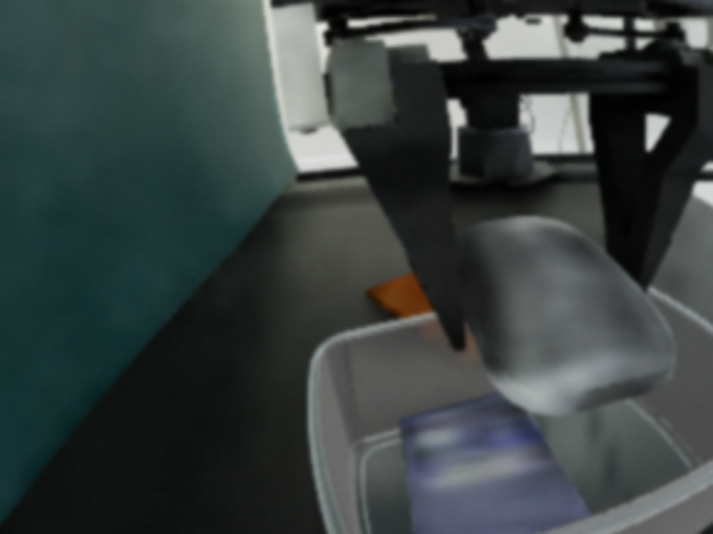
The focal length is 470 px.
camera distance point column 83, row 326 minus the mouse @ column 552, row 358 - 22.4 cm
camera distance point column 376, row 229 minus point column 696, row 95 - 52.5 cm
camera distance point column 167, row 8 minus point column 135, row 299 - 8.2 cm
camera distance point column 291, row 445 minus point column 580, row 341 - 15.9 cm
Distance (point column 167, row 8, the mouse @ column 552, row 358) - 58.5 cm
